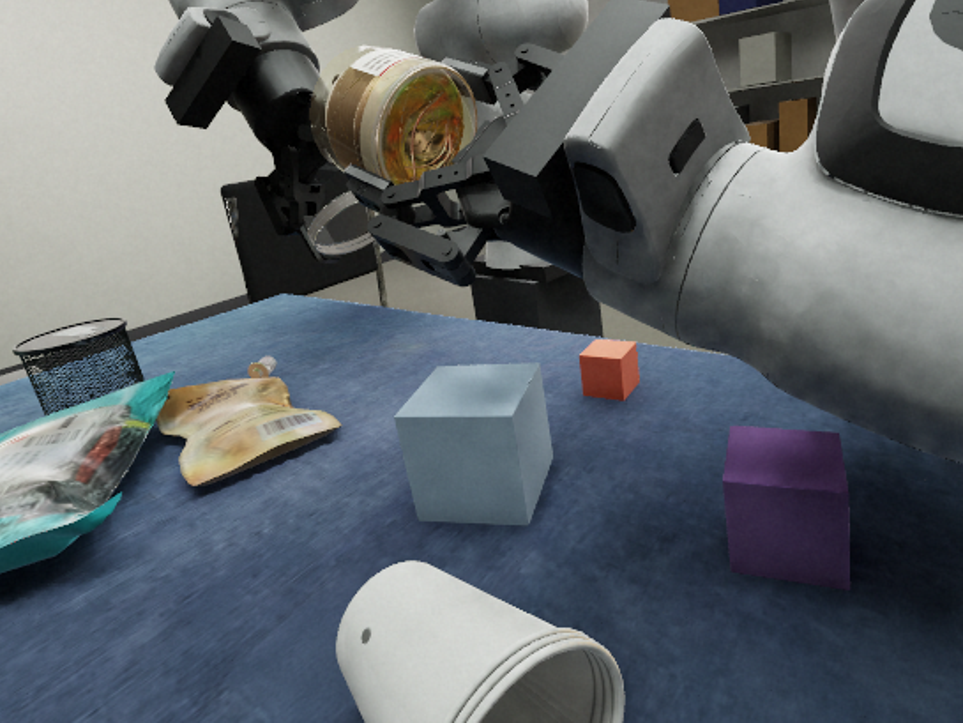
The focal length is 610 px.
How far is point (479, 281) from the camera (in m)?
0.93
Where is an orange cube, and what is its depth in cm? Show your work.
Pixel: (605, 361)
Edge pixels: (609, 339), (609, 399)
Apparent span = 399 - 339 = 60 px
Actual span: about 4.8 cm
Depth = focal length * actual span / apparent span = 610 * 4.8 / 60 = 48.8 cm
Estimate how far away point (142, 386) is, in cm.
51.9
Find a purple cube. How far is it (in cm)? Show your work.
Pixel: (767, 499)
Edge pixels: (786, 429), (786, 579)
Apparent span = 579 - 429 = 150 px
Actual span: about 6.8 cm
Depth = focal length * actual span / apparent span = 610 * 6.8 / 150 = 27.7 cm
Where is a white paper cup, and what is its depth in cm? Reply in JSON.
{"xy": [428, 656], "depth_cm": 19.0}
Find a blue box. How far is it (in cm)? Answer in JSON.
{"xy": [469, 425], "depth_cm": 32.6}
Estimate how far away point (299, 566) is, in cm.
33.1
